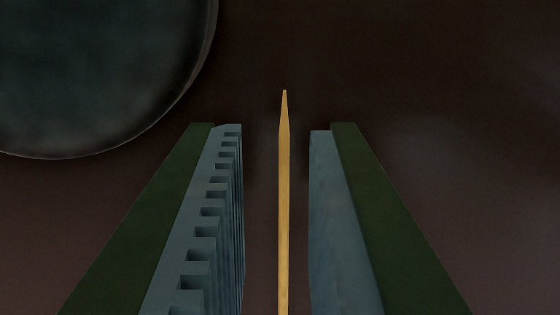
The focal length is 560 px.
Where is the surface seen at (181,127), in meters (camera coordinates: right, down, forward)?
(-0.018, -0.005, 0.101)

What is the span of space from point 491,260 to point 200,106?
0.063m

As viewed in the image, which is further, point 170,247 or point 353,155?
point 353,155

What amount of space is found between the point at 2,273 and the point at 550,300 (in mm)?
108

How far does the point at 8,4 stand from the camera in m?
0.081

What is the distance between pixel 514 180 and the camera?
10.4 centimetres

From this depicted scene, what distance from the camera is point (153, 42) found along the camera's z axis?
0.083 metres

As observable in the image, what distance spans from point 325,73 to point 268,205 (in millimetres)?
27

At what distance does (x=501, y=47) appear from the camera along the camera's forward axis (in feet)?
0.316

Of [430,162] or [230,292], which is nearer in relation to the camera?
[230,292]

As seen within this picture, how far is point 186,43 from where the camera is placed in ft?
0.272

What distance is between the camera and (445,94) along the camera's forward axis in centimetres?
9.9

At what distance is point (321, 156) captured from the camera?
0.069 m

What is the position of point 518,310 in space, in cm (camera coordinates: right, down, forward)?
(4.8, 3.1, 11.3)

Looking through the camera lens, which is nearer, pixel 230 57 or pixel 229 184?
pixel 229 184

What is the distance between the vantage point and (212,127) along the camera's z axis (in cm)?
7.8

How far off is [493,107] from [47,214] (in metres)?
0.084
